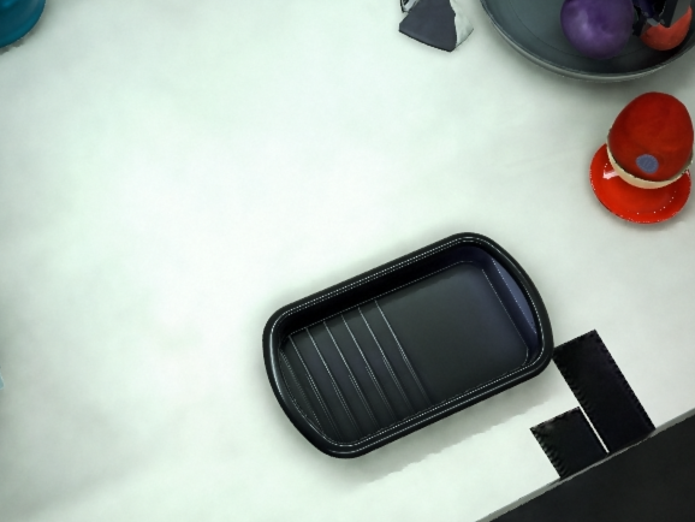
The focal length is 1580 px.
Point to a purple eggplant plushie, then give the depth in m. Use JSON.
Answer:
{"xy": [589, 31], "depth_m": 1.514}

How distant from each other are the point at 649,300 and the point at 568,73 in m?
0.239

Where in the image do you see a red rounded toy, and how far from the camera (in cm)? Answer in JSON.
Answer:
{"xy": [649, 126], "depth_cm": 143.8}

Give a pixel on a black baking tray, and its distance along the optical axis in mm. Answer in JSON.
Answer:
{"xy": [426, 359], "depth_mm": 1416}

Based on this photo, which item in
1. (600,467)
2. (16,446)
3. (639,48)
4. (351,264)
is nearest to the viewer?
(16,446)

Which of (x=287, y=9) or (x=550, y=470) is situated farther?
(x=287, y=9)

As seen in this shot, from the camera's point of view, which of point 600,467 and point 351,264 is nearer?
point 351,264

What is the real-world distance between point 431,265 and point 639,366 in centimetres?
20.8

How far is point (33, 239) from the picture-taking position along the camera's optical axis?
1.447 meters

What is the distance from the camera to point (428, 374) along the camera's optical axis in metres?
1.409

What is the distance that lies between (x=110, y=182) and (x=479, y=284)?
1.168 feet

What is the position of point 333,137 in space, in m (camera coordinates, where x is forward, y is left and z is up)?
(1.514, 0.013, 0.118)

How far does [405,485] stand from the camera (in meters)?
1.366

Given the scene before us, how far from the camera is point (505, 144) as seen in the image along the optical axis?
1.522 metres

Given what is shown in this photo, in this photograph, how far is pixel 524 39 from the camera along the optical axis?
1.567 m

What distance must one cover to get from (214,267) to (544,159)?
0.334 meters

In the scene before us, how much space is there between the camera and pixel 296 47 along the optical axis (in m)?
1.556

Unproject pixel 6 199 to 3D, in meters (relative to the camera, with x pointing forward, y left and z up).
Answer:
(1.464, 0.315, 0.057)

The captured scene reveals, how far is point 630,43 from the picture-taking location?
5.158ft

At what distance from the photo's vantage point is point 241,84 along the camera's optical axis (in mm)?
1533
